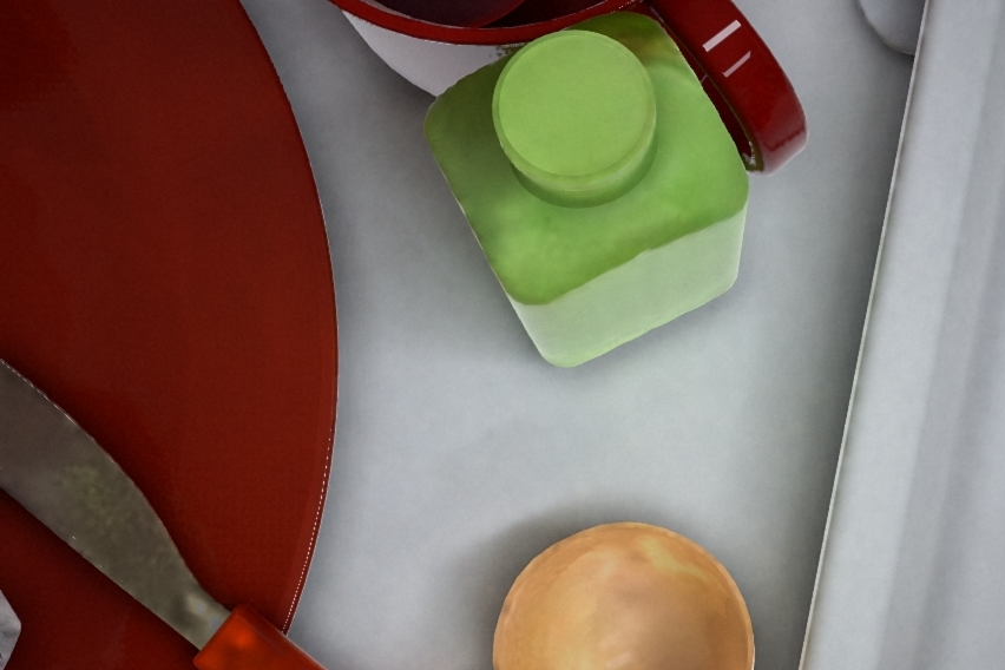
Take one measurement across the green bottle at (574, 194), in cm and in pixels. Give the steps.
True size ≈ 4.1 cm
Opposite edges: (479, 244), (721, 119)
Apparent size = sqrt((721 - 479)^2 + (244 - 119)^2) = 272 px
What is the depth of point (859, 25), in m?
0.447
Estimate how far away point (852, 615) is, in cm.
40.4
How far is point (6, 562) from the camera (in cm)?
43.6
